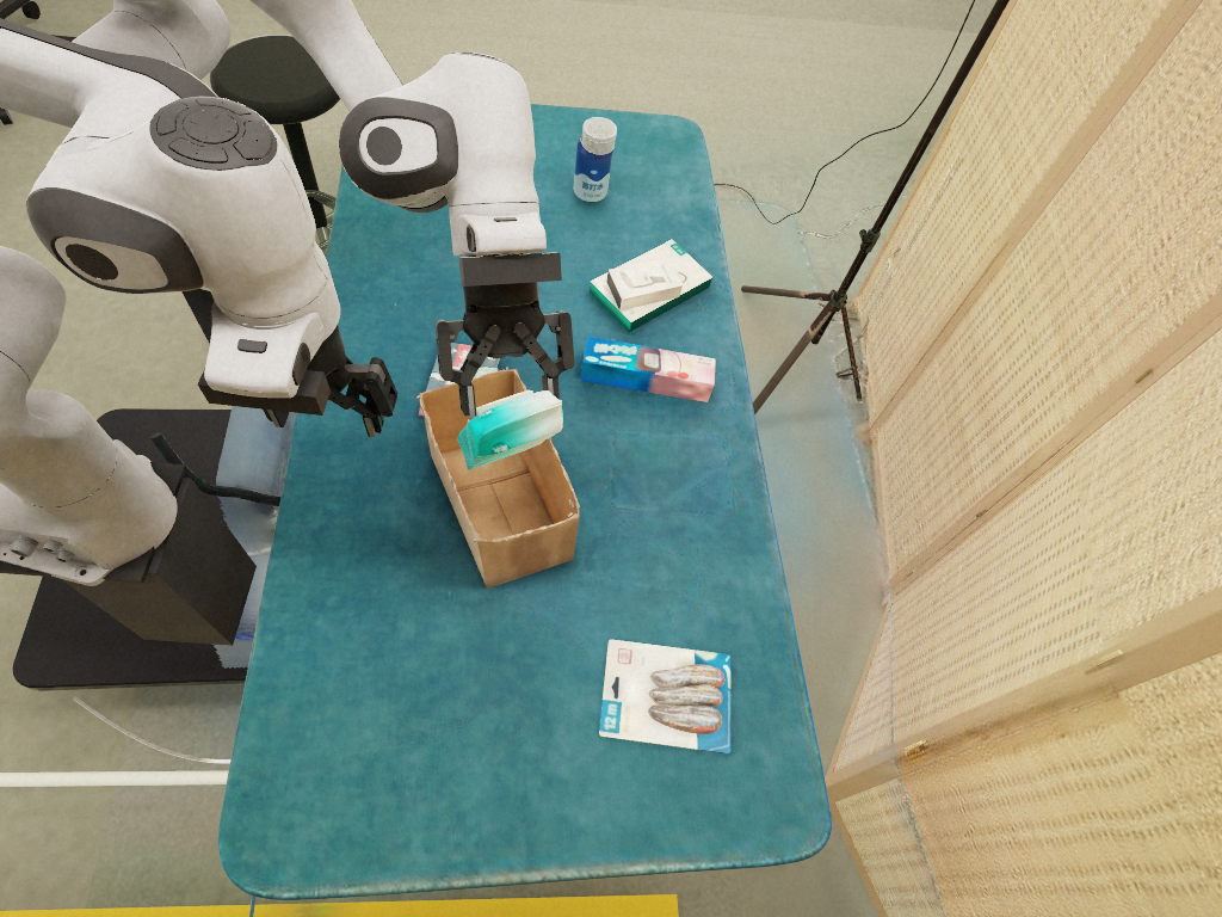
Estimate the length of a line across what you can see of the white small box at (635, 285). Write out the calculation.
Physical size ≈ 11.5 cm
Opposite edges: (611, 291), (677, 275)
Apparent size = √((677 − 611)² + (291 − 275)²) = 68 px
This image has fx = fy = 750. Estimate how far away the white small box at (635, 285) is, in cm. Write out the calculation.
Depth = focal length × physical size / apparent size = 750 × 11.5 / 68 = 126.8 cm
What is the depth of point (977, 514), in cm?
149.9
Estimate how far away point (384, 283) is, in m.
1.251
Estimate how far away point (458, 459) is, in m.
1.092
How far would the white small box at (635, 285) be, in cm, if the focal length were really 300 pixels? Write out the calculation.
Depth = focal length × physical size / apparent size = 300 × 11.5 / 68 = 50.7 cm
